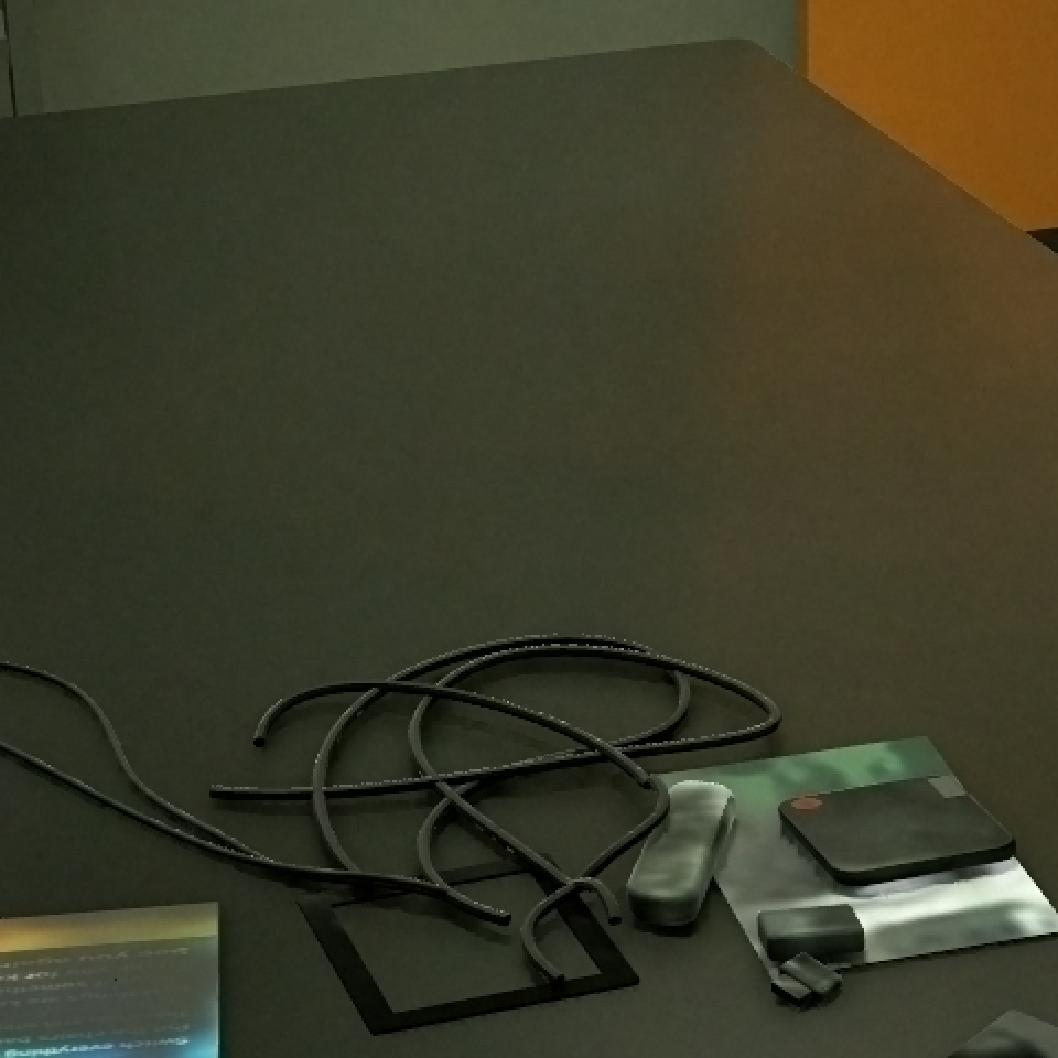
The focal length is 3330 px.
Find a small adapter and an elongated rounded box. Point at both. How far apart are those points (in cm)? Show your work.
Small adapter: at (816, 940), depth ≈ 142.3 cm
Elongated rounded box: at (702, 825), depth ≈ 151.1 cm
Offset in the image plane ≈ 6.4 cm
Depth offset = 151.1 − 142.3 = 8.8 cm
Straight-line distance = √(offset in the image plane² + depth offset²) = √(6.4² + 8.8²) = 10.9 cm
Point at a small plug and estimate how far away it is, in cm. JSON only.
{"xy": [787, 986], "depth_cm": 139.9}
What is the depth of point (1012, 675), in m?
1.687
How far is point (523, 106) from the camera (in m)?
2.669
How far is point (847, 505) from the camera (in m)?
1.896
